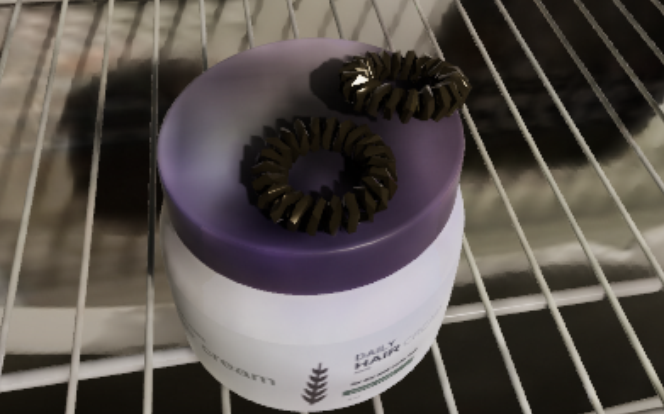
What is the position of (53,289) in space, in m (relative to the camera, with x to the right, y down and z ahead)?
(-0.267, 0.077, 0.659)

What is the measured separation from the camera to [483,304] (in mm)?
258

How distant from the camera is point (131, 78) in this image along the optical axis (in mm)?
480

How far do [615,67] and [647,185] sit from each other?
0.665 feet

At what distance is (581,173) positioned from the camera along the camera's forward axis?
661mm

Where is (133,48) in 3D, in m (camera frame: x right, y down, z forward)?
(-0.138, -0.111, 0.460)

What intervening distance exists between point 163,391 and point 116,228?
333 millimetres

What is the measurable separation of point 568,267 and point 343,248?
0.703 metres

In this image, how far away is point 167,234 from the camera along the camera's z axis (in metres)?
0.201

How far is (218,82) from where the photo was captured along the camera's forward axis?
205 millimetres

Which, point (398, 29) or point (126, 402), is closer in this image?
point (398, 29)

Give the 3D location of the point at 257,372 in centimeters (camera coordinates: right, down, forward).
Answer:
(-2.2, 4.9, 20.5)

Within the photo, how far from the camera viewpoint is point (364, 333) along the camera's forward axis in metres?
0.189

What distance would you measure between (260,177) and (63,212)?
1.512 ft

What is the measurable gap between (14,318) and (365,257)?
615 millimetres

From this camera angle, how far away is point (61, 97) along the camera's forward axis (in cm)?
48.3

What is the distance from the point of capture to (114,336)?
2.439 feet

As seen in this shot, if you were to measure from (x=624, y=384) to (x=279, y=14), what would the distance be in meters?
1.000

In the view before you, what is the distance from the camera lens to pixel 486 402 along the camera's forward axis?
3.618ft
